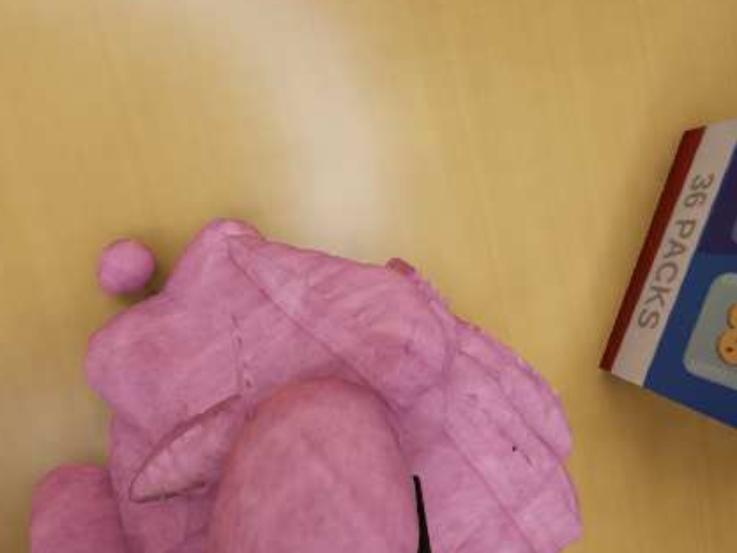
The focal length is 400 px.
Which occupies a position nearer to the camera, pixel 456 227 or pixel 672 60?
pixel 456 227

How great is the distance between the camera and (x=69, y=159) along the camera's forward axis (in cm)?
16.4

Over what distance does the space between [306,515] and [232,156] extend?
0.15 metres

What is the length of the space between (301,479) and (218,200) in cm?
14.0

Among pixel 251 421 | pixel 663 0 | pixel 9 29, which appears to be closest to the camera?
pixel 251 421

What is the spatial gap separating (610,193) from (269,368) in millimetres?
214

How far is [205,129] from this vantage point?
0.17m

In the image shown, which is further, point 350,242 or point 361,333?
point 350,242

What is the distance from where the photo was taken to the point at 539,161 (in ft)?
0.71

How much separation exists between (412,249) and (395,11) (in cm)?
11.6

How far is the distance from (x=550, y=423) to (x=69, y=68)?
22.9 cm

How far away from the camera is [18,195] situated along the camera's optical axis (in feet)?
0.53

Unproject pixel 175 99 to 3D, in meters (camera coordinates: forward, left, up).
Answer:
(0.170, 0.083, 0.077)

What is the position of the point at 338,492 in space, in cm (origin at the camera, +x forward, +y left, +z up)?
(6.9, 0.5, -3.6)

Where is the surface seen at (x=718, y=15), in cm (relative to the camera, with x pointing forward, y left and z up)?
(23.5, -21.1, 15.9)

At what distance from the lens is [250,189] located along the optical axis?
0.597 ft

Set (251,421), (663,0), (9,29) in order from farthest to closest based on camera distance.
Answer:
(663,0) → (9,29) → (251,421)

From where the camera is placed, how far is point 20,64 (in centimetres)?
15.6

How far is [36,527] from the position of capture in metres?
0.13

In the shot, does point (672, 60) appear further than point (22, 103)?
Yes

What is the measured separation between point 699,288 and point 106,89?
0.29 metres

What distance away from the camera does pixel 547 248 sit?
0.732 feet

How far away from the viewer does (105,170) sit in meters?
0.17
